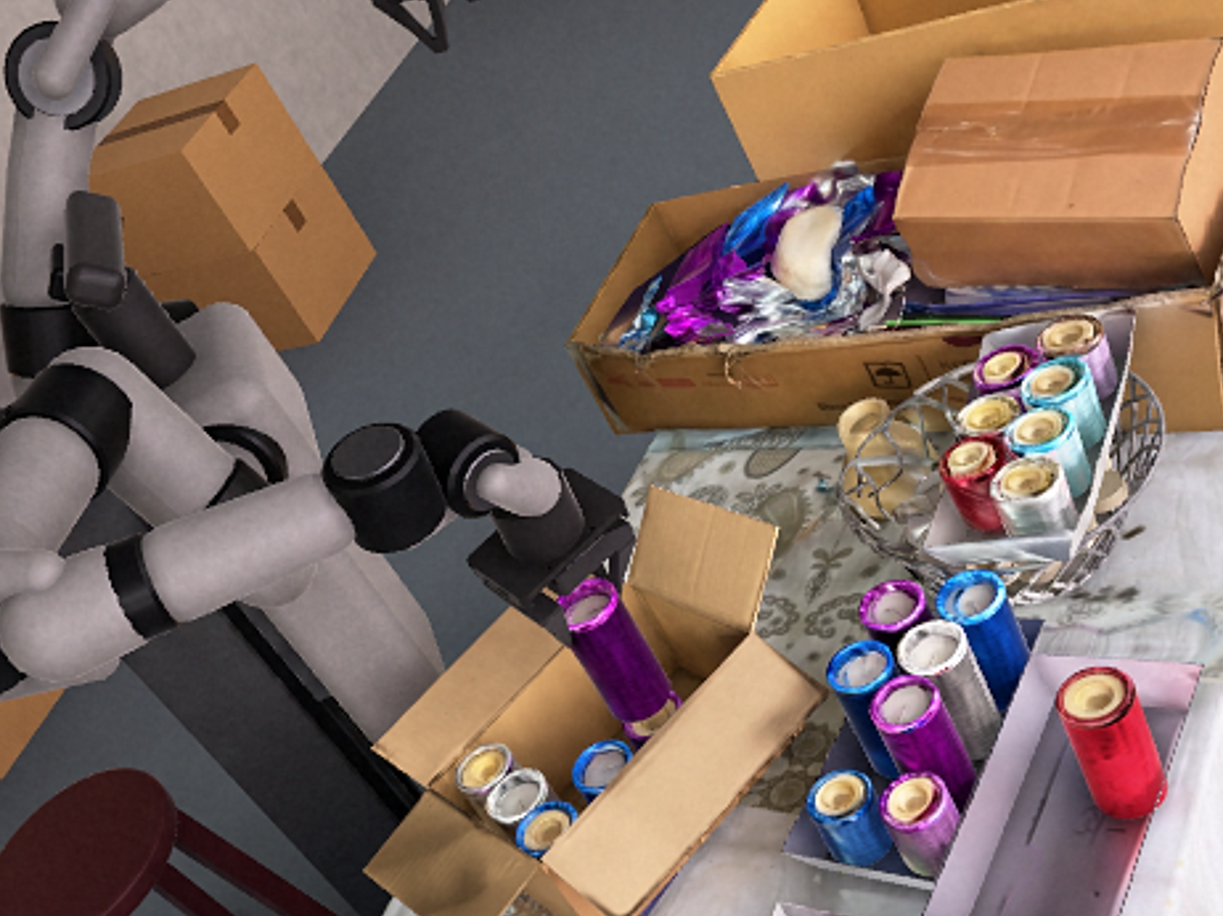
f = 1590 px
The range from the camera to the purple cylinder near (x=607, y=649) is 1144 millimetres.
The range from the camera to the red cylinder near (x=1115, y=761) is 1070 millimetres.
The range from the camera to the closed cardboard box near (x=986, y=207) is 1374 millimetres.
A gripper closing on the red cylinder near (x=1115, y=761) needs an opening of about 50 millimetres.
